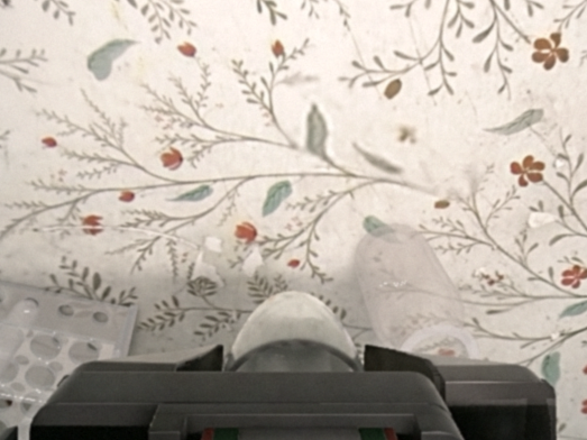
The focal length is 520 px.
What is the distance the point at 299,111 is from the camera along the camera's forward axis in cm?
26.1

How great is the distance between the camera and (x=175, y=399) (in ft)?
0.312

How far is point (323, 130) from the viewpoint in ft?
0.874

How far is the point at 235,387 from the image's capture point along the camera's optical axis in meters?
0.099

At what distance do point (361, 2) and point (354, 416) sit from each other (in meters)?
0.200

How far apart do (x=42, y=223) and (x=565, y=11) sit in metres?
0.289

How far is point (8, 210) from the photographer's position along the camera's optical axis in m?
0.276

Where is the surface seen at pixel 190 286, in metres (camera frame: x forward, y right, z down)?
(0.304, -0.059, 0.034)

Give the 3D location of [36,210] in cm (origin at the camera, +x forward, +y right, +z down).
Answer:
(27.7, -13.7, -0.8)

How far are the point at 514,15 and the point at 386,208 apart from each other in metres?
0.118

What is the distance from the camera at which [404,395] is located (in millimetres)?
97

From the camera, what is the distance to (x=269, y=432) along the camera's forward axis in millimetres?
90

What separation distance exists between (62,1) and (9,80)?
48 millimetres

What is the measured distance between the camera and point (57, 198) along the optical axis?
0.275m

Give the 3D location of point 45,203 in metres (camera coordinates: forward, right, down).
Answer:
(0.276, -0.131, -0.011)

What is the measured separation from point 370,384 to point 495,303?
244 mm

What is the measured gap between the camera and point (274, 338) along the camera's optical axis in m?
0.155
